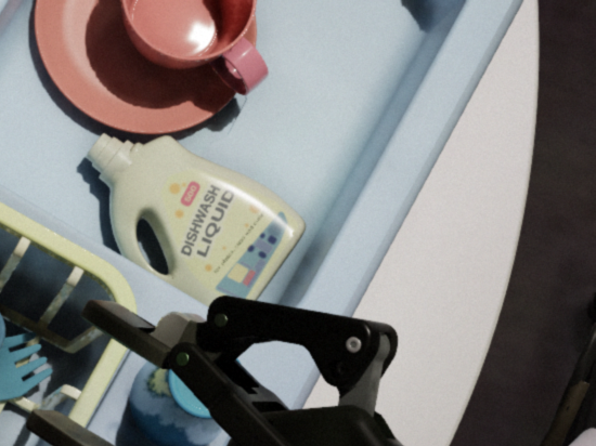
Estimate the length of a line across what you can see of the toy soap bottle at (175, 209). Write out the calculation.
Real span: about 9.5 cm
Endpoints: (86, 157), (278, 270)
Span in pixels = sqrt((278 - 86)^2 + (270 - 157)^2) = 223 px
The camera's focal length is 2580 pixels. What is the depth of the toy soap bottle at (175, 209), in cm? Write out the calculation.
Distance from the camera = focal length * real span / span in pixels = 2580 * 9.5 / 223 = 109.9 cm
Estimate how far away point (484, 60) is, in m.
1.097
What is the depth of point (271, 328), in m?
0.862
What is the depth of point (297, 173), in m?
1.133
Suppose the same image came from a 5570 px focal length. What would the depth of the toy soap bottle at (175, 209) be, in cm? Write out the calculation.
Distance from the camera = focal length * real span / span in pixels = 5570 * 9.5 / 223 = 237.3 cm
